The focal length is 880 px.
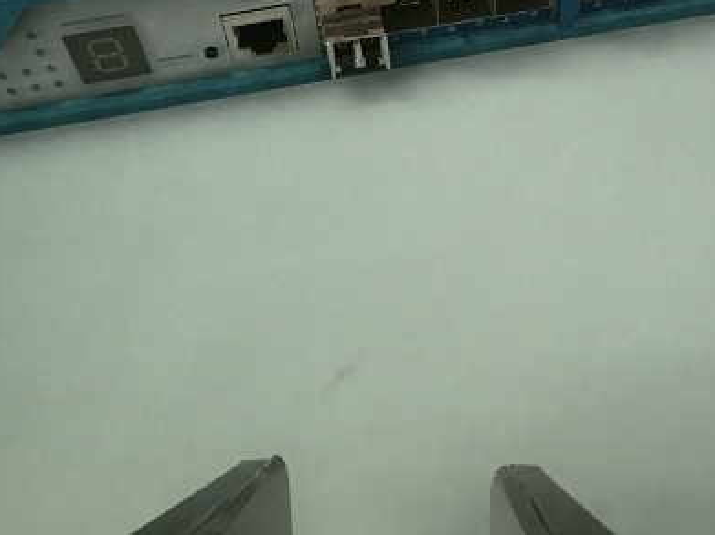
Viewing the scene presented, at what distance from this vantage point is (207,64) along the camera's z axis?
220 mm

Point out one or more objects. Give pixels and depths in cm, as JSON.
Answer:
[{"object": "silver transceiver module", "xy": [357, 33], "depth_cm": 20.5}]

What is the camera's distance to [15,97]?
22.0cm

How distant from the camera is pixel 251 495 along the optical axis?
0.09 meters

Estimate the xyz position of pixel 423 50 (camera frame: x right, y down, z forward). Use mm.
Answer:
(17, -55, 222)

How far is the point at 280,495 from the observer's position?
4.02 inches

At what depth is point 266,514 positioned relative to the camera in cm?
9.5

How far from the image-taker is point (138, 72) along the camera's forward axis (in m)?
0.22

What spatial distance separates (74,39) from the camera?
0.21m

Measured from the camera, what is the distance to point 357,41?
206mm

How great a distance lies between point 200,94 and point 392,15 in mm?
52

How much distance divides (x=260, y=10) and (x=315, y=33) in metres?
0.01

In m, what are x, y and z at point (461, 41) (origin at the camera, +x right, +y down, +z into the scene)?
(0.027, -0.057, 0.222)
